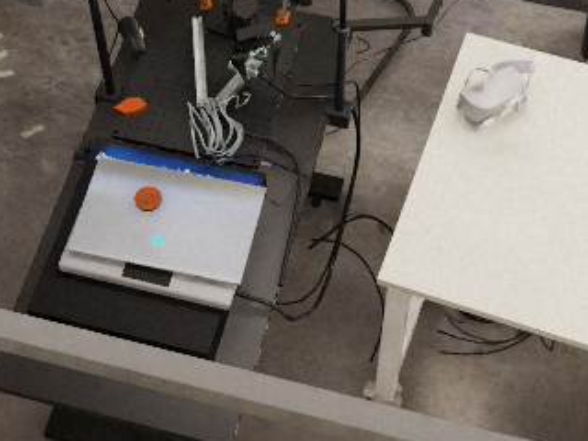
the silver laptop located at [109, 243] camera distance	3.04 m
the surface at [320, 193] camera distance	4.02 m
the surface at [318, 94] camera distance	3.42 m
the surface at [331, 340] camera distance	3.89 m
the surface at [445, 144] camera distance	3.35 m
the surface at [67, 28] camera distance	4.46 m
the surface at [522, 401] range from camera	3.81 m
